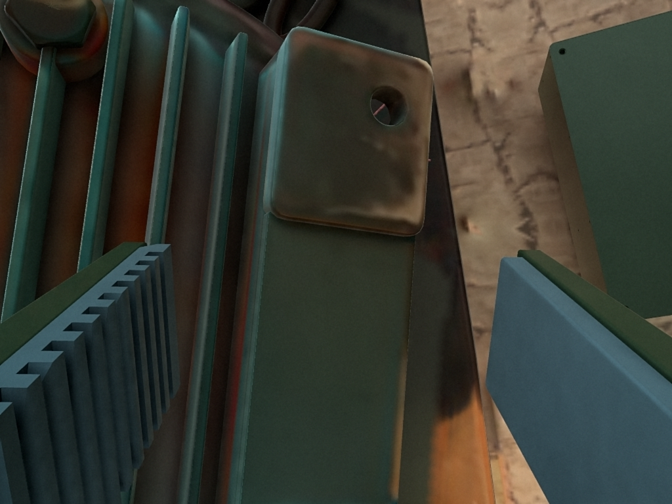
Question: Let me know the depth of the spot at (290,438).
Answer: I'd estimate 5.4 inches.

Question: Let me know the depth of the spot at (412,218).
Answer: I'd estimate 5.9 inches.

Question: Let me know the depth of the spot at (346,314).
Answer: I'd estimate 5.7 inches.

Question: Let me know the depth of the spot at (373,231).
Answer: I'd estimate 5.8 inches.

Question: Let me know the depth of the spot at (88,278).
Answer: I'd estimate 2.5 inches.

